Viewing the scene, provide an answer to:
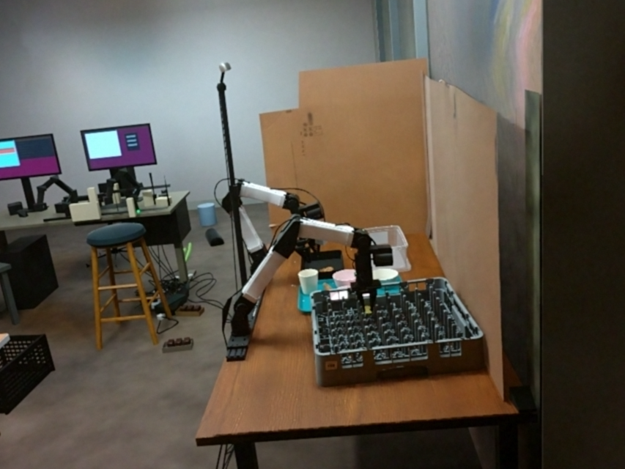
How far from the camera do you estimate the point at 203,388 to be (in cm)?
336.2

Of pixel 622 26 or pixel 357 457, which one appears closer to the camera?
pixel 622 26

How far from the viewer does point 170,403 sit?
3247 millimetres

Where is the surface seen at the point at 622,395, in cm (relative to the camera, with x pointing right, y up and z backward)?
(77.6, -40.3, -156.4)

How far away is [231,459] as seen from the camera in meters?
2.742

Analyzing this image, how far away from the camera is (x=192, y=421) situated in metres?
3.068

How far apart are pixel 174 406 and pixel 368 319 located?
1.533 metres

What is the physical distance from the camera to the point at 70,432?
3.082 m

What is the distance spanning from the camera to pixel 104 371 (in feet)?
12.014

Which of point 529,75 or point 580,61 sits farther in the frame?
point 529,75

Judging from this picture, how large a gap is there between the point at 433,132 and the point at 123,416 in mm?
2086

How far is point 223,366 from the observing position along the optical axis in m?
1.997

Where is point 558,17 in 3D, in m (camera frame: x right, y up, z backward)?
(0.516, 0.453, -1.307)

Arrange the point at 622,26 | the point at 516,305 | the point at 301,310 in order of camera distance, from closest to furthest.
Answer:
the point at 622,26 < the point at 516,305 < the point at 301,310

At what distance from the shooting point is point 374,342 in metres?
1.987

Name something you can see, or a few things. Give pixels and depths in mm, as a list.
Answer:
- grey dishwasher rack (362, 371): 1801 mm

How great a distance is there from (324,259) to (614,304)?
1526 millimetres

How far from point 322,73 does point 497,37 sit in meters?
1.345
